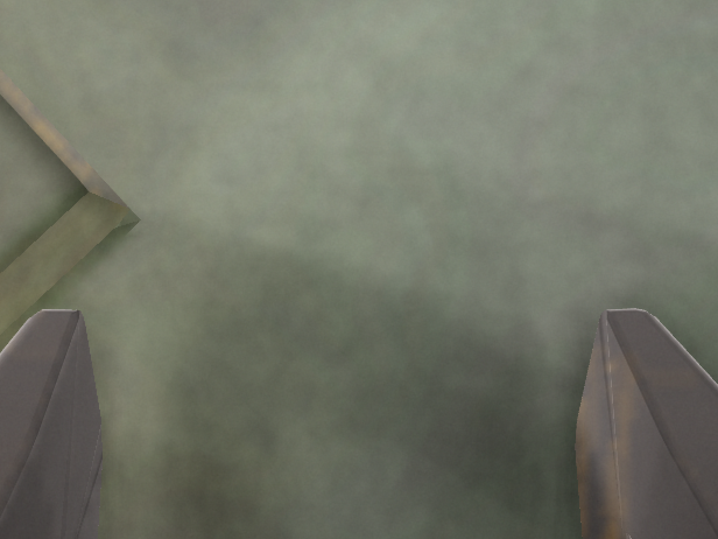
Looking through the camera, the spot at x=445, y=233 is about 110 mm away.
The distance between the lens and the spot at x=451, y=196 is 110 mm.
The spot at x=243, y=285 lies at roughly 109 mm from the camera.
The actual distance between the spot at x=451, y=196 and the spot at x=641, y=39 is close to 20 mm.
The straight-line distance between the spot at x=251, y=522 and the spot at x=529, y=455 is 23 mm.
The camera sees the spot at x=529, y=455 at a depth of 109 mm.
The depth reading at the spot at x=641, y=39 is 111 mm.
